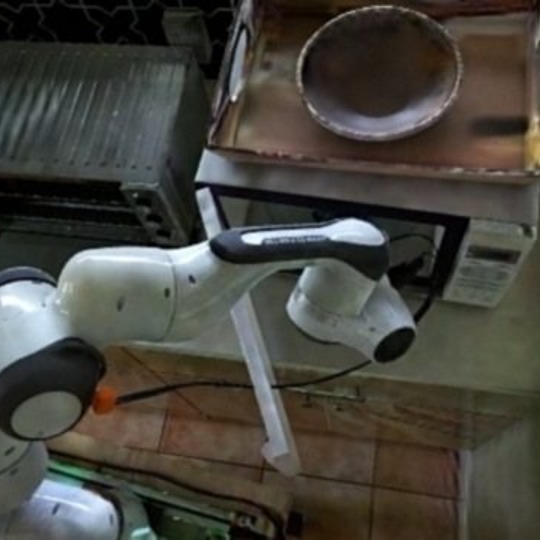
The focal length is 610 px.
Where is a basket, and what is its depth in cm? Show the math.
Pixel: (359, 96)
Endpoints: (295, 73), (463, 73)
Apparent size = 463 − 295 = 168 px
True size ≈ 25.1 cm
Depth = focal length × true size / apparent size = 610 × 25.1 / 168 = 91.1 cm
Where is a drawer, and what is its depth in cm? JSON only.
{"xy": [335, 387], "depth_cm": 129.6}
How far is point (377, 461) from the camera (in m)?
1.938
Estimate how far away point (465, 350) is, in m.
1.116
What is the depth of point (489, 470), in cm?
160.3
